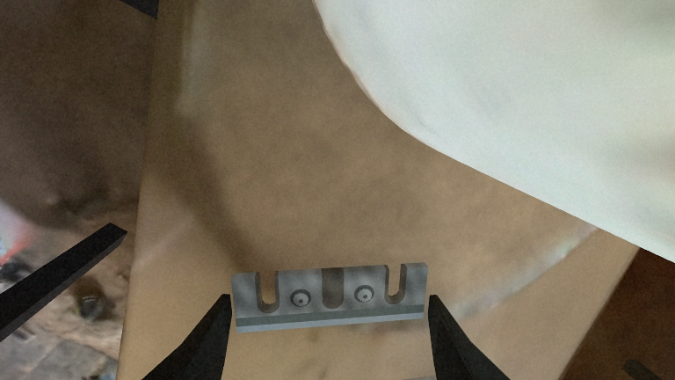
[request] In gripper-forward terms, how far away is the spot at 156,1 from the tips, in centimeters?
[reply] 28 centimeters
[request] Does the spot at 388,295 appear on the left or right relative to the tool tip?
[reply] right
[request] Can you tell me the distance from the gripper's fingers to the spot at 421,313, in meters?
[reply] 0.04 meters
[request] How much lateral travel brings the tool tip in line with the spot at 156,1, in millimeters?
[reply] 200 millimeters left
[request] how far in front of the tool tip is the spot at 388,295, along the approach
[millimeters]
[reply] 8 millimeters
